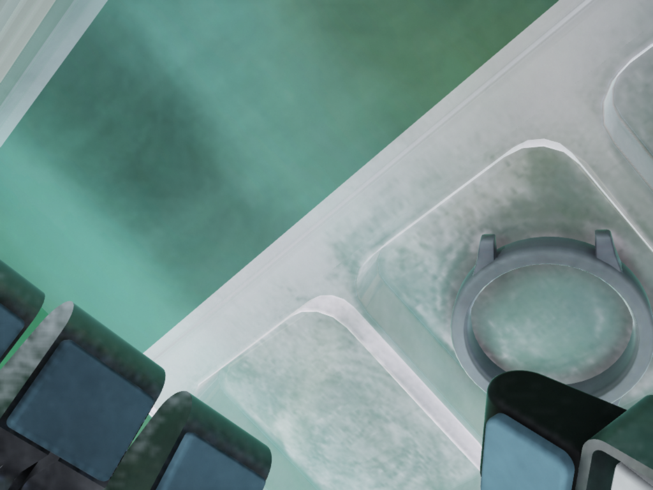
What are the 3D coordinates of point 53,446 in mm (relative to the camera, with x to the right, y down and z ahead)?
(-48, 36, 121)

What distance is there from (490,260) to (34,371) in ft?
0.357

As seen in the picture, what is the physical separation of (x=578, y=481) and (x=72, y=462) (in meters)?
0.091

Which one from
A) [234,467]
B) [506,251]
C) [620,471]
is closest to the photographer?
[620,471]

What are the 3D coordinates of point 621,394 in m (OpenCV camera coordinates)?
(0.076, 0.039, 0.177)

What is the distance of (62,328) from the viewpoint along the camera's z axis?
12.8cm

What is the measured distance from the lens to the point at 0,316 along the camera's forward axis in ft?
0.375

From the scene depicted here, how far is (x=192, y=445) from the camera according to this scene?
136 millimetres

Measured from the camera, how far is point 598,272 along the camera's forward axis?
16.5 centimetres

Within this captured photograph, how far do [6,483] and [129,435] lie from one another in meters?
0.023

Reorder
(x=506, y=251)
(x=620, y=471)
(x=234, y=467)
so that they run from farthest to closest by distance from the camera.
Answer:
(x=506, y=251), (x=234, y=467), (x=620, y=471)

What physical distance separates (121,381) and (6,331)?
2.5 cm

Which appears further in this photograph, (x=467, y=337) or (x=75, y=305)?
(x=467, y=337)

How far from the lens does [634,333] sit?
0.174 meters

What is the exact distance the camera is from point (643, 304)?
0.543ft

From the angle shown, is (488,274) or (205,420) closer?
(205,420)

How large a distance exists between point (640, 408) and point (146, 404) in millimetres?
93

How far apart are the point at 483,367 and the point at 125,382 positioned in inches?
3.96

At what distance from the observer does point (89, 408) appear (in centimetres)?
12.6

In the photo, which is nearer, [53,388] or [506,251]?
[53,388]

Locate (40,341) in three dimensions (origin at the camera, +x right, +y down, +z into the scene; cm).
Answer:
(-5.5, 1.8, 13.1)

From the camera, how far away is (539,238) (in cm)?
17.4

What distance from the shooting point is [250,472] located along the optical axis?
0.144 meters
